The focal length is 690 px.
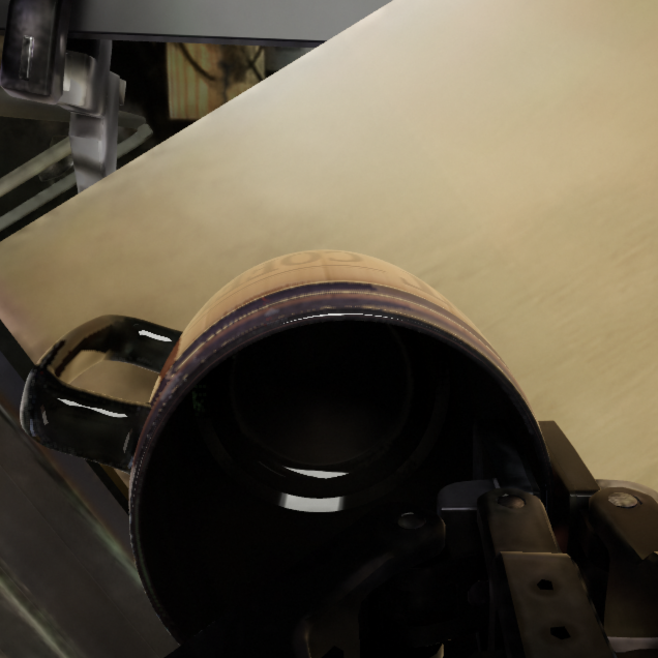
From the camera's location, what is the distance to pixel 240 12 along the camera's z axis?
312 millimetres

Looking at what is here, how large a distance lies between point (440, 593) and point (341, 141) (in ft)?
0.568

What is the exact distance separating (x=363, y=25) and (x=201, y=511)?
170 millimetres

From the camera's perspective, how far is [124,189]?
245 mm

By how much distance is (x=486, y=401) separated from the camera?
0.640 ft

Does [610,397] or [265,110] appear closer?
[265,110]

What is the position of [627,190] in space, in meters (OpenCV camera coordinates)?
(0.114, -0.053, 0.264)

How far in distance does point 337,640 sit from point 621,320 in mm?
218

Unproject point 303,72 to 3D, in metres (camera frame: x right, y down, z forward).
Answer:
(-0.009, -0.089, 0.242)

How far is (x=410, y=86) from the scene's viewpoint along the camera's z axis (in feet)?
0.809

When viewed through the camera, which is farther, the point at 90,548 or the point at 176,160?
the point at 90,548

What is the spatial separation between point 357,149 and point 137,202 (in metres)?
0.081

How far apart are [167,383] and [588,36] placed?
0.668ft

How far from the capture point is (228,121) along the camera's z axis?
0.243 meters

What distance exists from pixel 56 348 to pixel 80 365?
20 mm

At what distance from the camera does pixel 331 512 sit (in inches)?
9.24

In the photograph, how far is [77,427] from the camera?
141 mm

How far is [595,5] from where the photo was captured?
246mm

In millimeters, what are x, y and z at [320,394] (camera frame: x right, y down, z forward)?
(-3, 22, 235)

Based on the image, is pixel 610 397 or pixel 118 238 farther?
pixel 610 397

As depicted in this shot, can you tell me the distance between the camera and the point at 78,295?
9.94 inches
